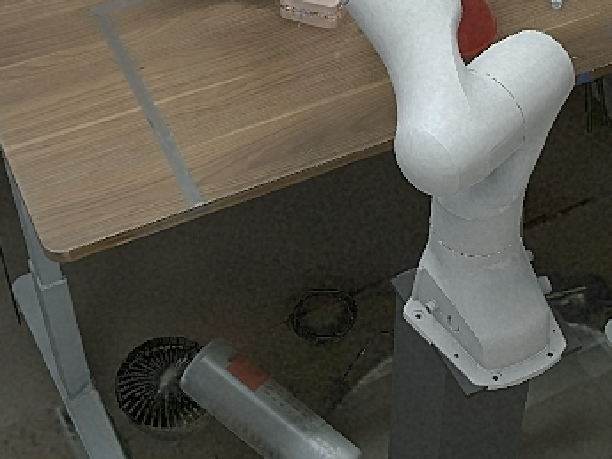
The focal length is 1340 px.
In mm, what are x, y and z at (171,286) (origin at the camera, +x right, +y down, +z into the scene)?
(-289, 121, 2893)

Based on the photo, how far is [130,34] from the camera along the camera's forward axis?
6.948ft

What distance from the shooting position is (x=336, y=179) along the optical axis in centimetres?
308.5

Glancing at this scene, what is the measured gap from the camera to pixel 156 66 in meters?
2.068

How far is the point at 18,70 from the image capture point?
2.068m

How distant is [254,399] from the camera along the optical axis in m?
2.499

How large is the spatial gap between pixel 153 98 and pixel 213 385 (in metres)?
0.695

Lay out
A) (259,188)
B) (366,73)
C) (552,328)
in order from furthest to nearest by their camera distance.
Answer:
(366,73) → (259,188) → (552,328)

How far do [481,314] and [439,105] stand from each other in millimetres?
322

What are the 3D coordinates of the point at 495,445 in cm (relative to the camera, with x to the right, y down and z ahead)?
(27.7, 31.5, 195.8)

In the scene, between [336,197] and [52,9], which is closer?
[52,9]

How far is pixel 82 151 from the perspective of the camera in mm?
1951

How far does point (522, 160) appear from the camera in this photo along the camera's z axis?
154.7 centimetres

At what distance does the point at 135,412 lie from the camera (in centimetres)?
262.3

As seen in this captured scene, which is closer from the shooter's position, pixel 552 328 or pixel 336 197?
pixel 552 328

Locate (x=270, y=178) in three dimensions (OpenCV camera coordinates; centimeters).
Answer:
(-5.1, -7.3, 190.9)

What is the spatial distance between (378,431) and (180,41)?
0.943m

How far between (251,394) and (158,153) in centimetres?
70.4

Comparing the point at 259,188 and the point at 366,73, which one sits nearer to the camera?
the point at 259,188

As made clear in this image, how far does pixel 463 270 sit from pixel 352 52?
0.563 metres

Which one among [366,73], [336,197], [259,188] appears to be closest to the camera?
[259,188]

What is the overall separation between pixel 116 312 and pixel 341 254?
500 millimetres

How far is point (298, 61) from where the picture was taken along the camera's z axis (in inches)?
81.47
